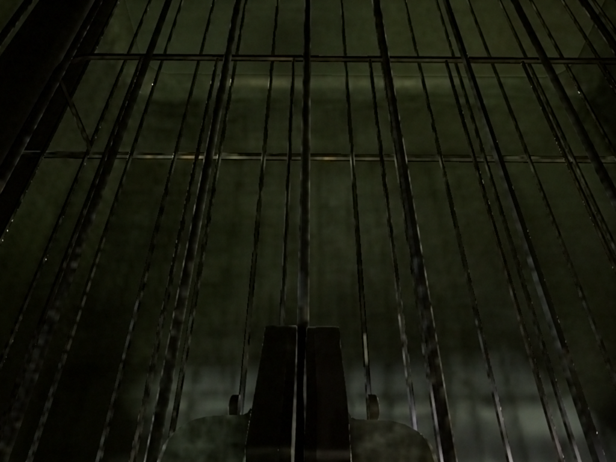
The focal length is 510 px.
How far from the camera would you say the point at (97,283) is?
(1) 41.7 cm
(2) 78.0 cm
(3) 145.8 cm
(4) 272.5 cm
Answer: (1) 41.7 cm
Find the distance between the wire rack @ (151,370) and the camera.
(1) 37.2 cm
(2) 16.2 cm
(3) 56.3 cm
(4) 24.5 cm
Answer: (2) 16.2 cm
Depth comparison between the point at (379,79) and the oven rack @ (177,328): which is farther?
(1) the oven rack @ (177,328)
(2) the point at (379,79)
Answer: (2) the point at (379,79)
